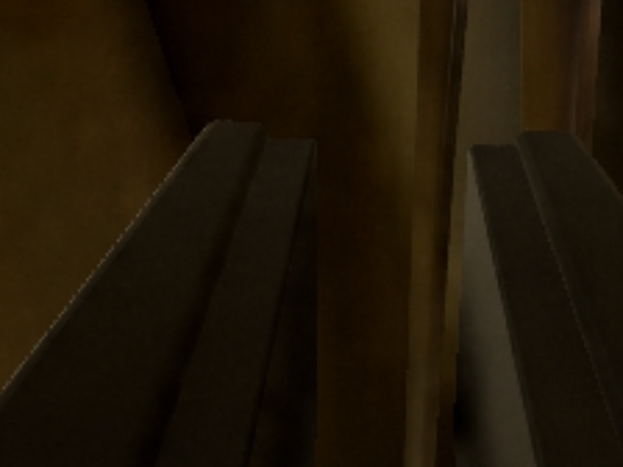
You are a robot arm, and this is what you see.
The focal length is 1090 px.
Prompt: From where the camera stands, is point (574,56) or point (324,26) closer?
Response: Point (574,56)

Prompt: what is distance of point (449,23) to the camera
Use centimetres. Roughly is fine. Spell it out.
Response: Seven centimetres

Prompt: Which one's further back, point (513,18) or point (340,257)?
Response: Point (340,257)

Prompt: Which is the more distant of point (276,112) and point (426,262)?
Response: Point (276,112)

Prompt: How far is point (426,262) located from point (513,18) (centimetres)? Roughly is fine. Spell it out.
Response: Three centimetres

